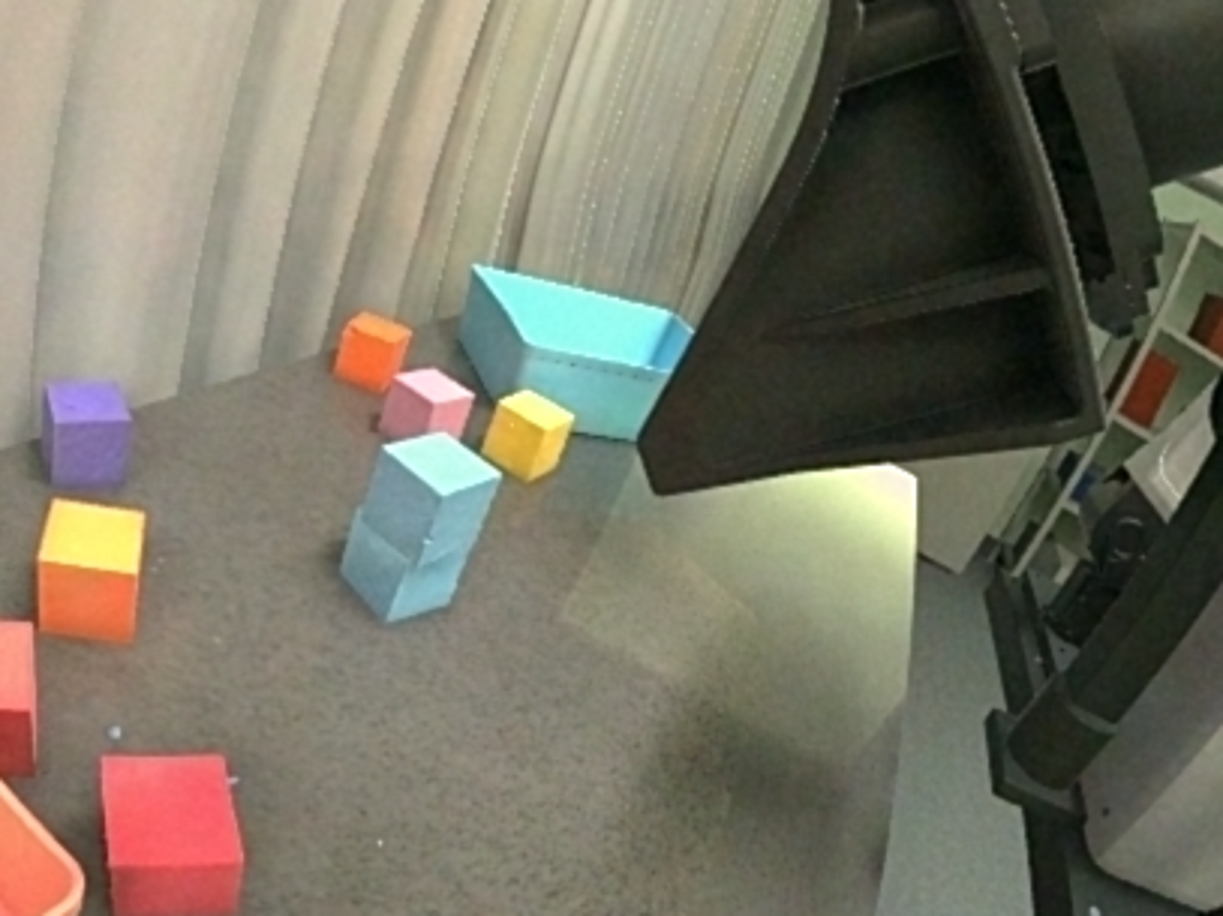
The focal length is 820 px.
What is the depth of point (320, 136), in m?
0.79
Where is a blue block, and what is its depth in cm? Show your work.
Pixel: (443, 479)
Opposite edges: (391, 546), (462, 446)
Apparent span = sqrt((462 - 391)**2 + (546 - 446)**2) = 123 px
Physical span ~ 8.4 cm
Depth = focal length * physical span / apparent span = 820 * 8.4 / 123 = 56.0 cm
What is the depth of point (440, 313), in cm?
118.3
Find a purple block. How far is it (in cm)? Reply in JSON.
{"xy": [70, 439], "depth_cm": 54.9}
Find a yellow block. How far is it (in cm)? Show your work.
Pixel: (518, 430)
Opposite edges: (508, 471), (544, 399)
Apparent span = sqrt((544 - 508)**2 + (471 - 399)**2) = 80 px
Physical span ~ 8.3 cm
Depth = focal length * physical span / apparent span = 820 * 8.3 / 80 = 85.1 cm
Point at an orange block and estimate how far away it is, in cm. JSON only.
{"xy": [73, 596], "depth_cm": 43.4}
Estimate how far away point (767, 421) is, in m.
0.13
